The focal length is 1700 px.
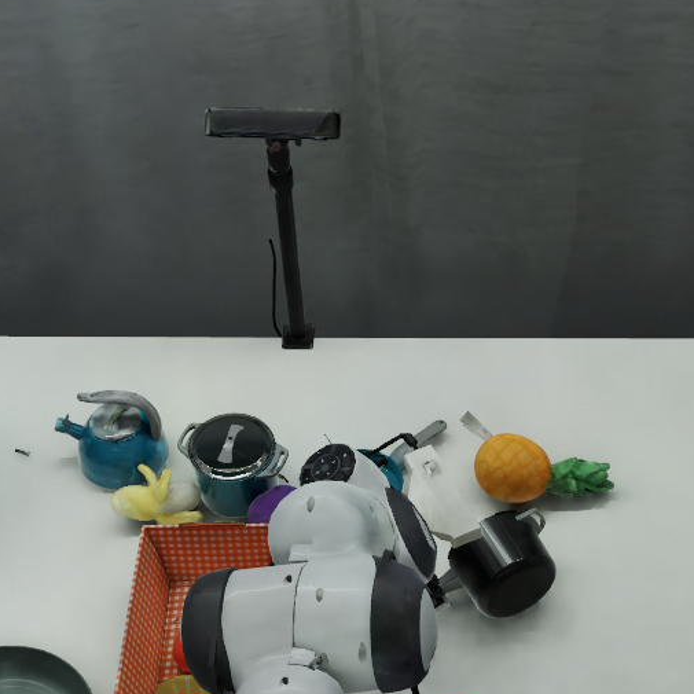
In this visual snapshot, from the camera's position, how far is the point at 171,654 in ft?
6.843

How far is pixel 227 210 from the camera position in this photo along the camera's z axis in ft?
9.528

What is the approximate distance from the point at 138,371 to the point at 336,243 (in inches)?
25.36

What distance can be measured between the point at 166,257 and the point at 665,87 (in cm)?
90.5

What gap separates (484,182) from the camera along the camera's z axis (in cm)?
286.6

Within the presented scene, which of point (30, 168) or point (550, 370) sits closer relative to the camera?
point (550, 370)

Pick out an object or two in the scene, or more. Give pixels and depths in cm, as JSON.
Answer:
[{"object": "yellow plush banana", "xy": [131, 499], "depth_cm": 219.8}, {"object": "black saucepan", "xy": [499, 565], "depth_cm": 202.3}, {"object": "toy pineapple", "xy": [527, 467], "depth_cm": 216.4}, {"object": "teal kettle", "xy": [113, 474], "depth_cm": 225.8}]

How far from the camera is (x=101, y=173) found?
2844 millimetres

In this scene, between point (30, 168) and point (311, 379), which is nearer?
point (311, 379)

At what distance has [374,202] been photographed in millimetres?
2909

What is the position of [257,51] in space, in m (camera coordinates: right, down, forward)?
(-0.141, -0.465, 2.663)

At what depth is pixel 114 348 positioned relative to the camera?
2465 mm

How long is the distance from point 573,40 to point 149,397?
2.895 ft

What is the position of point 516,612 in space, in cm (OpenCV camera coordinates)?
(20.7, 32.5, 208.5)

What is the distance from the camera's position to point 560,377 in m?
2.364

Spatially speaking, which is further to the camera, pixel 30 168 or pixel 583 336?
pixel 583 336

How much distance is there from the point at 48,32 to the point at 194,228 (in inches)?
18.10

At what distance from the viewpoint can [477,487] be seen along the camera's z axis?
7.350ft
